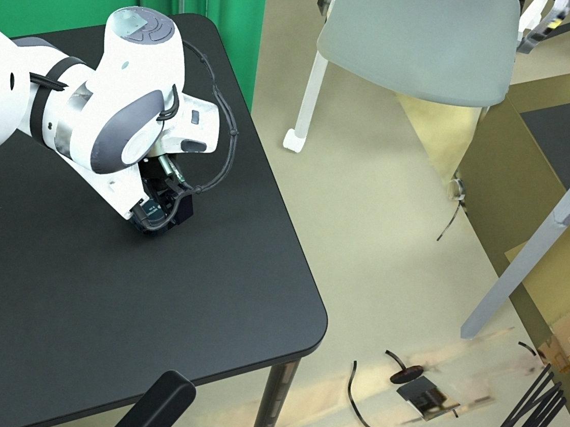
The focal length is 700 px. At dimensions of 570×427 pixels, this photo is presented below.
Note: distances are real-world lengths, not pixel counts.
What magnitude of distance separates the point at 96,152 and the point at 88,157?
11mm

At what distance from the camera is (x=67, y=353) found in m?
0.937

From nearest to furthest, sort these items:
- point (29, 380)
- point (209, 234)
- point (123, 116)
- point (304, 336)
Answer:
point (123, 116) < point (29, 380) < point (304, 336) < point (209, 234)

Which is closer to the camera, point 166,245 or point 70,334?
point 70,334

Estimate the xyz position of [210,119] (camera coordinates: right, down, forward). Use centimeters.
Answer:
(-9.2, -11.5, 86.3)

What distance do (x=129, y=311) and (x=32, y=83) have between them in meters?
0.384

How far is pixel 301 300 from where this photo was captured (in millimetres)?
1022

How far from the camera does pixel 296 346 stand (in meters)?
0.983

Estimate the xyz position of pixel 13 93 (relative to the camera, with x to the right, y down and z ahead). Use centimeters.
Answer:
(-19.7, -8.7, 50.5)

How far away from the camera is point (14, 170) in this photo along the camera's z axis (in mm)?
1080

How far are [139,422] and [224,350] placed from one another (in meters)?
0.331

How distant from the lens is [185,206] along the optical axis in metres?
0.926

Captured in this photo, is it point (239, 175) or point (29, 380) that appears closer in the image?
point (29, 380)

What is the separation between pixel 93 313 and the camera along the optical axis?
0.971m

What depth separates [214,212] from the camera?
108.3 centimetres

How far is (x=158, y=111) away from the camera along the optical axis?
2.423 ft

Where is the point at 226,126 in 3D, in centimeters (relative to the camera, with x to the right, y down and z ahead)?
(-9.9, -14.6, 117.6)

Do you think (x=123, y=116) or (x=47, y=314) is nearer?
(x=123, y=116)

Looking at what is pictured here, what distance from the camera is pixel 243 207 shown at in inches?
43.11

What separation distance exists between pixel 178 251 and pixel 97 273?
11.9 centimetres

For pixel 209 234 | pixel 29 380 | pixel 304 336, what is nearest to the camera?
pixel 29 380

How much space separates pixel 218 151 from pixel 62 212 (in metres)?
0.265

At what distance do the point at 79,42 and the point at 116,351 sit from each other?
587 millimetres
